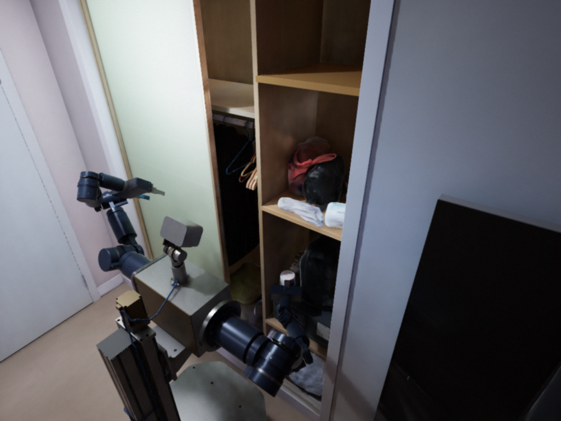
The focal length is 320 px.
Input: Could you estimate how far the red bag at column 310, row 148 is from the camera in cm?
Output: roughly 149.2 centimetres
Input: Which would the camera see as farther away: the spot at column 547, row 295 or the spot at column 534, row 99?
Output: the spot at column 547, row 295
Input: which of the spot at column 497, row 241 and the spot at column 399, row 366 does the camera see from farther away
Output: the spot at column 399, row 366
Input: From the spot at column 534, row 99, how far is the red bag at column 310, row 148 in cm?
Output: roughly 89.8 centimetres
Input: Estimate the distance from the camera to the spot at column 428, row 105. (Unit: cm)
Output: roughly 81.9 centimetres
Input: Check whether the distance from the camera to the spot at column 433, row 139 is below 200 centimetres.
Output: yes
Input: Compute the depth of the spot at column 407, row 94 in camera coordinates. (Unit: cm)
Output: roughly 83.8 centimetres
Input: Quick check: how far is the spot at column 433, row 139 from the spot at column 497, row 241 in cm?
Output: roughly 30.4 centimetres
